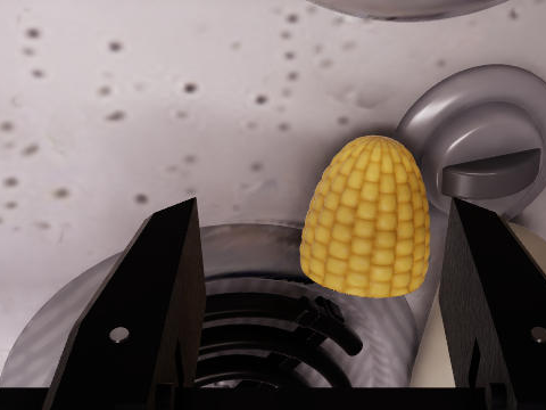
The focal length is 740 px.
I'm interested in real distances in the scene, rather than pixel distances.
The distance of the spot at pixel (x=405, y=242) from the spot at pixel (x=520, y=251) is about 6.6 centimeters.
The spot at pixel (x=405, y=242) appears at a camera distance of 18.5 centimeters.
Between the spot at pixel (x=431, y=167) and the spot at pixel (x=522, y=314), the one that comes first in depth is the spot at pixel (x=522, y=314).
Comparing the spot at pixel (x=520, y=251) with the spot at pixel (x=415, y=380), the nearer to the camera is the spot at pixel (x=520, y=251).
